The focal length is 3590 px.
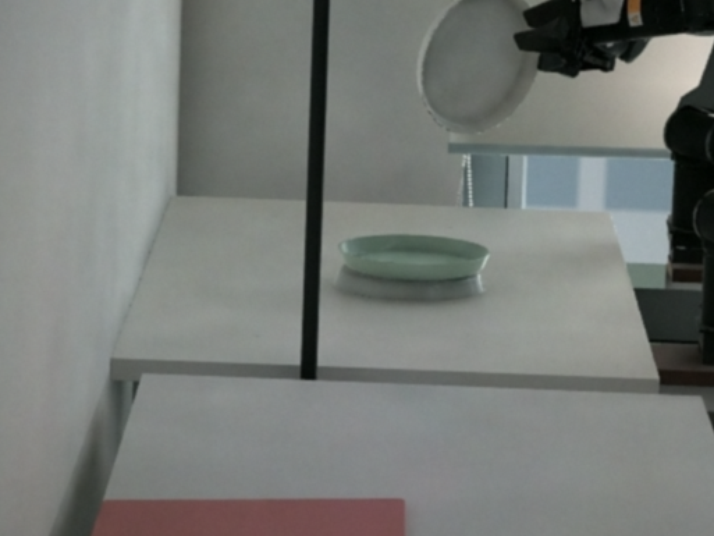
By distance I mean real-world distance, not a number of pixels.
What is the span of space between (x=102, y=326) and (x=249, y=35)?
1.277 m

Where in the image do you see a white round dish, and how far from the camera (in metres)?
(454, 68), 4.318 metres

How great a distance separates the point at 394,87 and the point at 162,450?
62.15 inches

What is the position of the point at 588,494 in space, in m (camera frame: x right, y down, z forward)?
(0.220, 0.216, 3.419)

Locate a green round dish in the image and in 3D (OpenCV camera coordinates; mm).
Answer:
(455, 263), at (118, -5, 4283)

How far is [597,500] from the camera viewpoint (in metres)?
3.400

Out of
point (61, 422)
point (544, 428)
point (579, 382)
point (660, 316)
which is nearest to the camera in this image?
point (61, 422)

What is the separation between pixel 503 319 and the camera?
13.779 feet

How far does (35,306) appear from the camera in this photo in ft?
10.035

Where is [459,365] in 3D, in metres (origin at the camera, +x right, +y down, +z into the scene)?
(0.114, 0.108, 3.956)

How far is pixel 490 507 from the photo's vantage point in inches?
132.29

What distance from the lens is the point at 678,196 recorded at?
468.2 centimetres

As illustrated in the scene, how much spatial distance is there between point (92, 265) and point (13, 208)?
797 millimetres

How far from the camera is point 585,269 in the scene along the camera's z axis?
451.0 cm

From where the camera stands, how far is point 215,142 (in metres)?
5.040

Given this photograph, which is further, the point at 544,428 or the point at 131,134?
the point at 131,134

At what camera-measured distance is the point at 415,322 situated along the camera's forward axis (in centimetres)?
416.7

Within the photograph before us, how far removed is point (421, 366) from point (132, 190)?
45.3cm

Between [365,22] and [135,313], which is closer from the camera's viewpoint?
[135,313]
